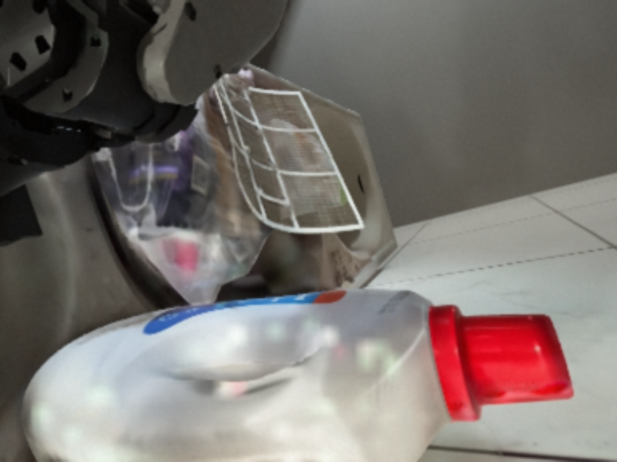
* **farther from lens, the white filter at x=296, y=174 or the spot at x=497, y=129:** spot at x=497, y=129
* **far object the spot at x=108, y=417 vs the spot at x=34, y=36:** spot at x=108, y=417
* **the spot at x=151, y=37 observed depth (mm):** 141
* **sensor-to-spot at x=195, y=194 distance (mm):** 338
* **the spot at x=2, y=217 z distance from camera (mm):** 210
